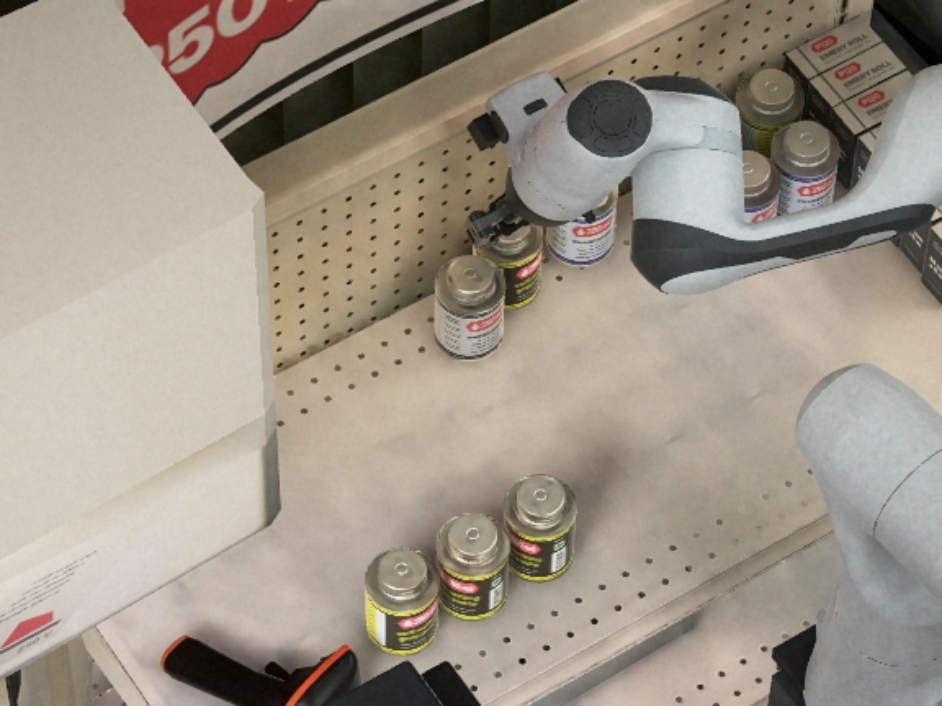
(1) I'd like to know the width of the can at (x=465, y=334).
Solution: 0.06 meters.
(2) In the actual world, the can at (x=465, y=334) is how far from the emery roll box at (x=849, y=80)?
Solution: 0.45 meters.
